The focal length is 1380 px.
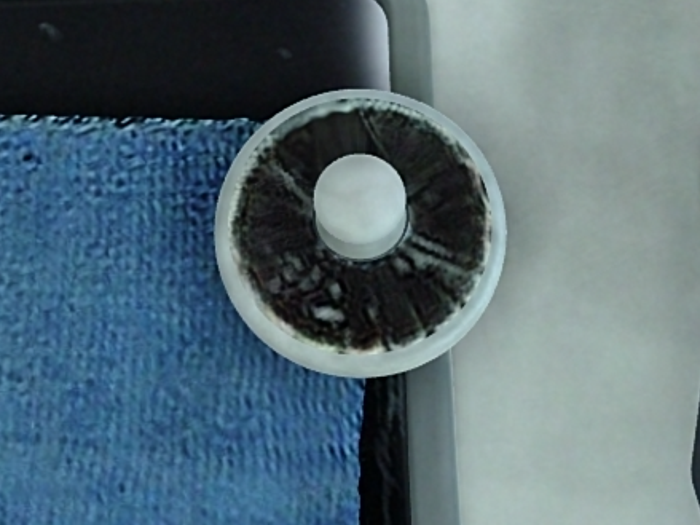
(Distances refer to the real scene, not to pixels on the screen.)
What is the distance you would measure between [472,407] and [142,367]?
0.187ft

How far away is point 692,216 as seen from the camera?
24.7 cm

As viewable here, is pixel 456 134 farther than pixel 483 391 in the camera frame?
No

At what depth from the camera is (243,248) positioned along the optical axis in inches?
8.44

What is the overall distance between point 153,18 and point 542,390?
0.10 metres

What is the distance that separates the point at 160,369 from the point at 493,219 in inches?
2.40

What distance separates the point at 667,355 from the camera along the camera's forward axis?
241 millimetres

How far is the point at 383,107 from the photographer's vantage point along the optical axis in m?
0.22

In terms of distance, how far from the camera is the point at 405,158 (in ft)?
0.71

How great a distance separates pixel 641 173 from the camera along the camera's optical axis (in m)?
0.25

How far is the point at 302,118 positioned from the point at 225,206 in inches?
0.72

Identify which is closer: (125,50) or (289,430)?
(289,430)

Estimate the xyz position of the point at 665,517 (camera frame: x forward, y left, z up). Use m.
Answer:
(0.235, -0.054, -0.043)

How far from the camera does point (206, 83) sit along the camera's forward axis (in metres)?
0.25

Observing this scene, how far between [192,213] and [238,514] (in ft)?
0.17

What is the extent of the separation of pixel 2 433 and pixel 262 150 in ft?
0.21

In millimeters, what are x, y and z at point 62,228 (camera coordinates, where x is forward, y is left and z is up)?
(236, 49, 6)

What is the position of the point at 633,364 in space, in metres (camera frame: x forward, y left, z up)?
(0.241, -0.050, -0.018)

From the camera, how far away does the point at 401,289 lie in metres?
0.21

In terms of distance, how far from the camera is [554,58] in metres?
0.26
